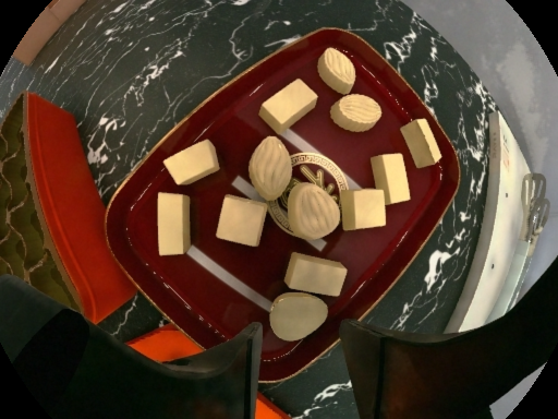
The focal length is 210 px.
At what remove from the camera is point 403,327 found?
14.8 cm

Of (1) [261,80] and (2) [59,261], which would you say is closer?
(2) [59,261]

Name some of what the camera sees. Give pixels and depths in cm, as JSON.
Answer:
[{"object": "red chocolate box", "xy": [62, 168], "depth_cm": 8.7}, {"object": "cream rectangular block", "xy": [292, 106], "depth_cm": 11.9}, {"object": "cream oval confection", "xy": [274, 159], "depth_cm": 11.6}, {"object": "cream block chocolate", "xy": [368, 204], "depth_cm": 12.2}, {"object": "cream rounded chocolate", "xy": [305, 318], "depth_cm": 11.9}]

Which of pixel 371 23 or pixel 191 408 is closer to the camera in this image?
pixel 191 408

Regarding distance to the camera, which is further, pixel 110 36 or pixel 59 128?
pixel 110 36

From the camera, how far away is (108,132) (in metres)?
0.122

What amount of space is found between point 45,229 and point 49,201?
1.8cm

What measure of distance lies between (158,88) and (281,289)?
172 millimetres

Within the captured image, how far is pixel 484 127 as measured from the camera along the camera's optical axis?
0.540 ft

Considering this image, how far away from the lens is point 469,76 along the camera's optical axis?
0.164 metres

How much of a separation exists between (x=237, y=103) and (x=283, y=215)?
8.2cm

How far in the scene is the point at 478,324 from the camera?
145 millimetres

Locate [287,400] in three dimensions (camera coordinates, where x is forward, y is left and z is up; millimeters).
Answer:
(136, -7, -172)

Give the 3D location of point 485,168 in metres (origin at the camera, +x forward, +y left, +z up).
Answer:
(0.162, -0.243, 0.048)

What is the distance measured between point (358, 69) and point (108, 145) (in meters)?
0.208

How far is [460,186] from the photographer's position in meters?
0.155

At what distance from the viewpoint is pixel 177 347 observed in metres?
0.127

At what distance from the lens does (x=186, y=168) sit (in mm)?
102
